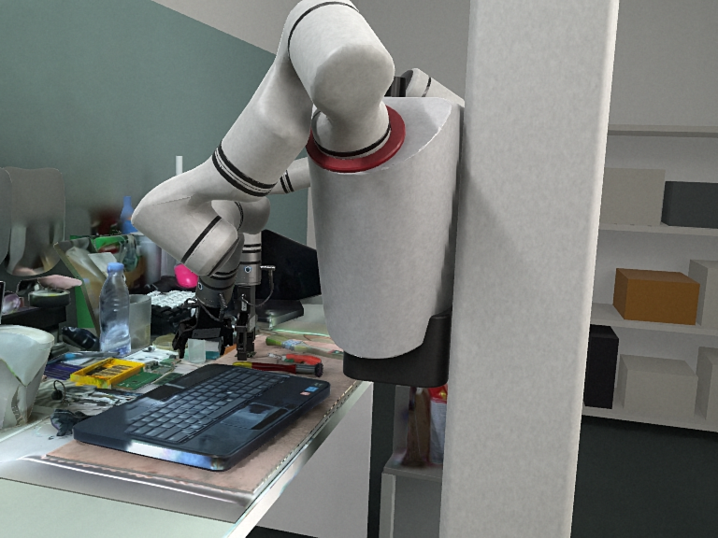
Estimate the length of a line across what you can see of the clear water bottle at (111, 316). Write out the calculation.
True span: about 5.7 cm
Edges: (99, 316), (129, 316)
Span in the image = 129 - 99 = 30 px
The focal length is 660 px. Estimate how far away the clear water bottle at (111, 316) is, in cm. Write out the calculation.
Distance = focal length * true span / span in the image = 660 * 5.7 / 30 = 125.4 cm
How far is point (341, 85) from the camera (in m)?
0.578
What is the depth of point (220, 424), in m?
0.939
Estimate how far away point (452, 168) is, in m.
0.739
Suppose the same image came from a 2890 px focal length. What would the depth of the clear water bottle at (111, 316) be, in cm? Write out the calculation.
Distance = focal length * true span / span in the image = 2890 * 5.7 / 30 = 549.1 cm
